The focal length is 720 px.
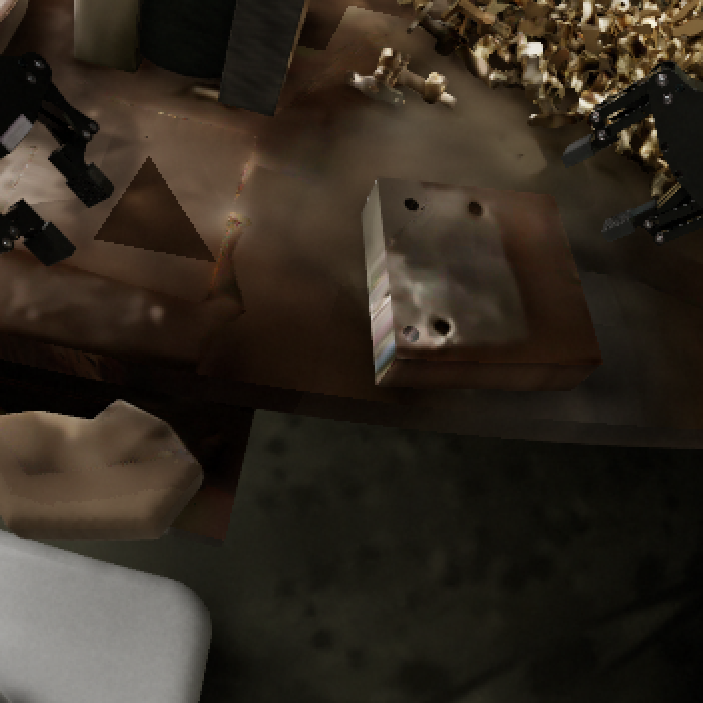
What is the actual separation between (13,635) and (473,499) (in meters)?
0.782

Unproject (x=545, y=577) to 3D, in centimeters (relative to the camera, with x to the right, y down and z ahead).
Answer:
(33.1, 40.1, 119.3)

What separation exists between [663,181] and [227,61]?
1.050 feet

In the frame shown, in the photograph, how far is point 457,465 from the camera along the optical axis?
1.252m

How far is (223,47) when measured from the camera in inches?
15.87

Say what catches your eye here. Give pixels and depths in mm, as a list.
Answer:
- metal plate [463, 277]: 374 mm

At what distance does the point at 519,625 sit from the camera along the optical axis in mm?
1141

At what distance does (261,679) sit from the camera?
1.001 metres

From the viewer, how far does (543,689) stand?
1096 mm

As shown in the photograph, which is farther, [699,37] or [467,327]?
[699,37]

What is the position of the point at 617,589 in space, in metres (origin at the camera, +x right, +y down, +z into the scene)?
(0.473, 0.446, 1.213)

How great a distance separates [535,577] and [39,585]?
0.806 meters

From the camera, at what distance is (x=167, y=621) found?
74.5cm

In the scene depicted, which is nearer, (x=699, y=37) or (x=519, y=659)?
(x=699, y=37)

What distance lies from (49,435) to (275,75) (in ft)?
0.799

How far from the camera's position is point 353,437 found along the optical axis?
1.226 metres

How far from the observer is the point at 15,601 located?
2.306ft
